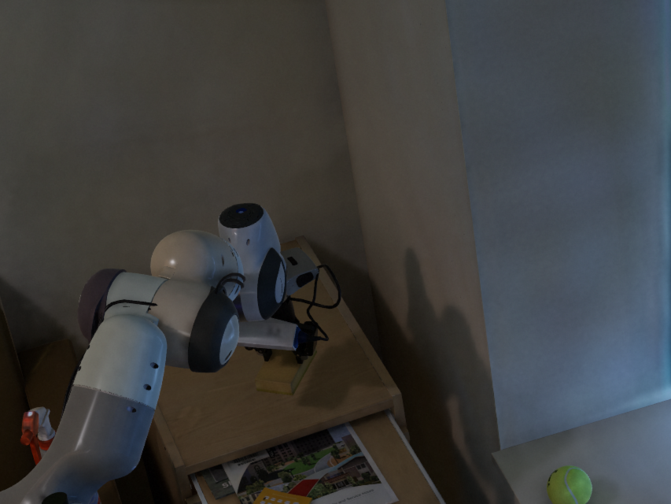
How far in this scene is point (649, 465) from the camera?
3.08 metres

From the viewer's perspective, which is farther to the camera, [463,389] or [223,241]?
[463,389]

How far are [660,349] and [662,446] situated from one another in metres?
0.15

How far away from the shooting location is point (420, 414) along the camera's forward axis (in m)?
3.76

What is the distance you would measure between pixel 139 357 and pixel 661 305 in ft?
3.00

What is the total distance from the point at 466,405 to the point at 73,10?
93.9 cm

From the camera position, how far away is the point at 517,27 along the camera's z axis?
277.8 cm

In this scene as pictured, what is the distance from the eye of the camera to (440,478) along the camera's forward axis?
3738 mm

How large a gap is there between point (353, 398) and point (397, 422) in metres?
0.09

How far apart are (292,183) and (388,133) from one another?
43.3 centimetres

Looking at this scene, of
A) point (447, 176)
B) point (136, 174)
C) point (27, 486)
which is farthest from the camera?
point (136, 174)

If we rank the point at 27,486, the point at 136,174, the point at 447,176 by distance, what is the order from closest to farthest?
the point at 27,486 → the point at 447,176 → the point at 136,174

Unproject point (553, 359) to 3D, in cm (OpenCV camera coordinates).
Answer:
(33.1, 16.3, 309.3)

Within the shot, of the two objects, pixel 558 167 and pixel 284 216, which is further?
pixel 284 216

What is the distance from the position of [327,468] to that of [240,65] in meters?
0.75

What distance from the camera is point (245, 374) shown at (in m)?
3.48

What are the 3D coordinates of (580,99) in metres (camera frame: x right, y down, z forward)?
(0.346, -0.215, 2.867)

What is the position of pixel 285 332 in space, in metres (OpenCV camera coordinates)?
(-0.077, 0.125, 3.141)

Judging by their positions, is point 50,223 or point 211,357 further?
point 50,223

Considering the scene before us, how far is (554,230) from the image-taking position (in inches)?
116.94

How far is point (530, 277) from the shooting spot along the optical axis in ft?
9.85

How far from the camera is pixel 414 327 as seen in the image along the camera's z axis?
140.83 inches

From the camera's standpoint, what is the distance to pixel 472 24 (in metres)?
2.76
